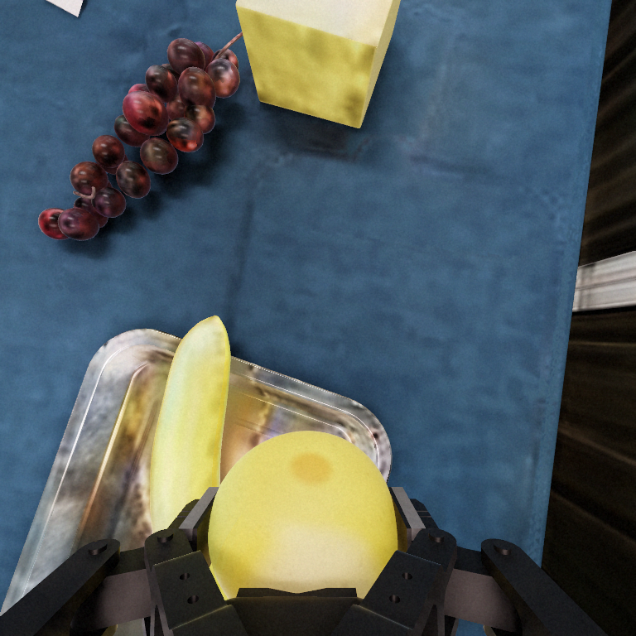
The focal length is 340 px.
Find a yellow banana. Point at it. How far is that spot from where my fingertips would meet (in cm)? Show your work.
Where the fingertips would meet: pixel (305, 507), depth ≈ 15.6 cm
Yellow banana: pixel (178, 426), depth ≈ 17.8 cm
Ahead = object depth - fingertip depth = 17.8 - 15.6 = 2.2 cm
Right of the fingertips ≈ -6.7 cm
Down from the fingertips ≈ -2.9 cm
Distance = √(ahead² + right² + down²) = √(2.2² + (-6.7)² + (-2.9)²) = 7.6 cm
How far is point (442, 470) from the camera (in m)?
0.215
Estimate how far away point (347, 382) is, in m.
0.218
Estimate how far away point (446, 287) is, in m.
0.221
